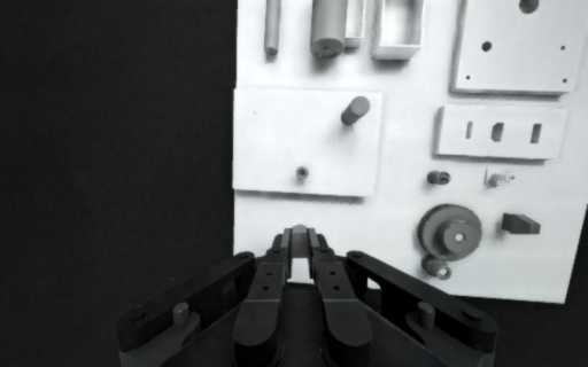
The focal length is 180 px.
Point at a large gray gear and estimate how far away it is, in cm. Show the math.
Position in the image: (439, 236)
Opposite edges: (442, 260), (456, 205)
Span in pixels = √((456 - 442)² + (260 - 205)²) = 57 px
Actual span ≈ 6.1 cm
Distance from the camera = focal length × actual span / span in pixels = 180 × 6.1 / 57 = 19.3 cm
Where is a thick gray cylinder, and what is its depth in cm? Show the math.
Position in the image: (325, 36)
Opposite edges: (311, 28), (345, 30)
Span in pixels = √((345 - 311)² + (30 - 28)²) = 34 px
Actual span ≈ 3.1 cm
Distance from the camera = focal length × actual span / span in pixels = 180 × 3.1 / 34 = 16.4 cm
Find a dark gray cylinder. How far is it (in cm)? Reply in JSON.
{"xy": [357, 114], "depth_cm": 14.8}
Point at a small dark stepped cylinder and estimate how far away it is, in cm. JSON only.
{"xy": [440, 180], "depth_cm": 18.6}
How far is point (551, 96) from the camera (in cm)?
18.5
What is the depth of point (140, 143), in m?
0.217
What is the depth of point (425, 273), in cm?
21.1
